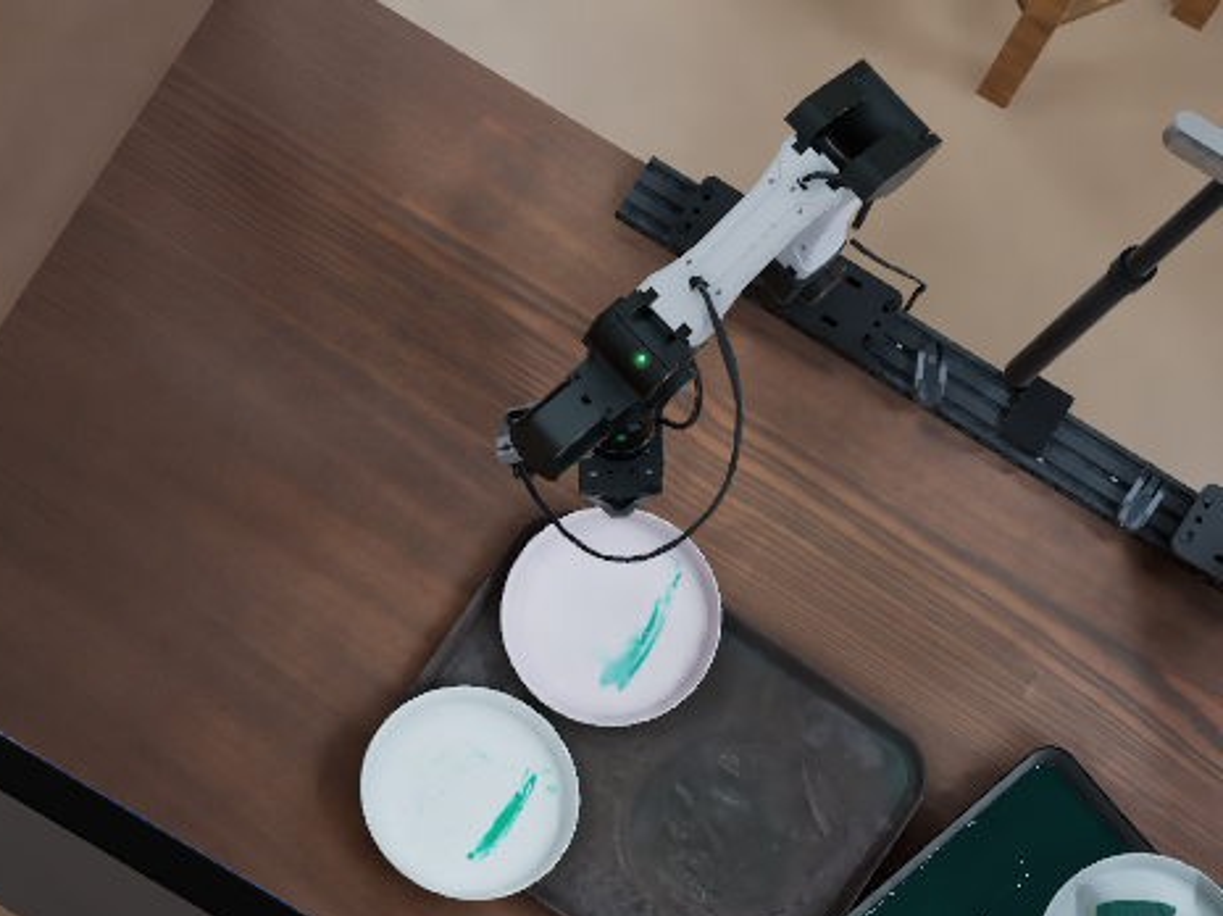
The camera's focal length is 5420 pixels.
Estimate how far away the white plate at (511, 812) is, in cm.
457.5
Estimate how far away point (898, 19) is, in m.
5.519
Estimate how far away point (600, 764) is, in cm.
455.6
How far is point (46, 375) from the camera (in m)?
4.600
